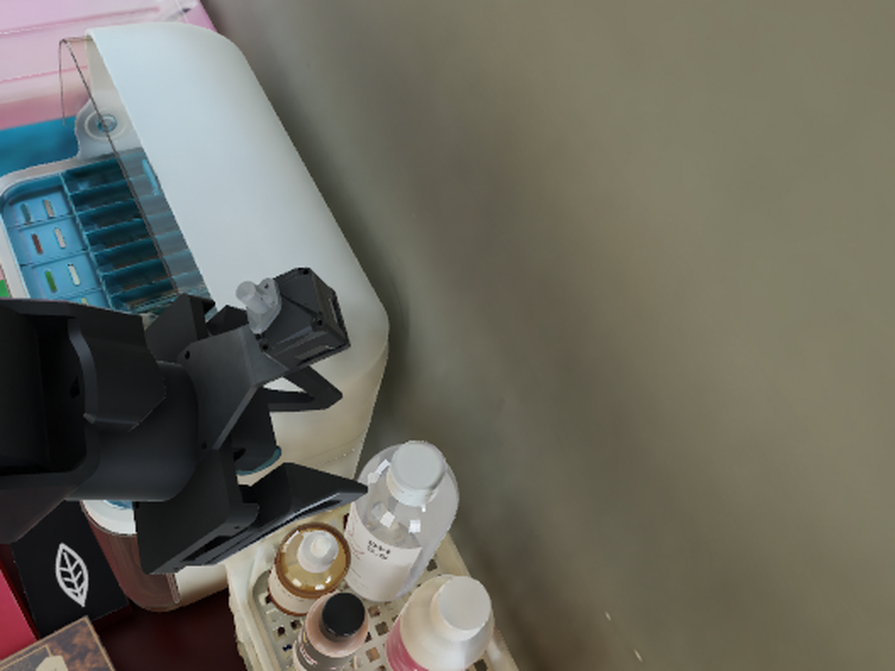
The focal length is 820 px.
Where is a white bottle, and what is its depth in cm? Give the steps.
Position in the image: (416, 644)
Opposite edges: (405, 604), (468, 667)
Apparent span = √((468 - 405)² + (667 - 604)²) = 89 px
Actual span ≈ 5.5 cm
Depth = focal length × actual span / apparent span = 820 × 5.5 / 89 = 50.7 cm
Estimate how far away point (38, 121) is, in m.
0.764
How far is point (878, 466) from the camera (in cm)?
27.9
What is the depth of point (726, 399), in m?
0.336
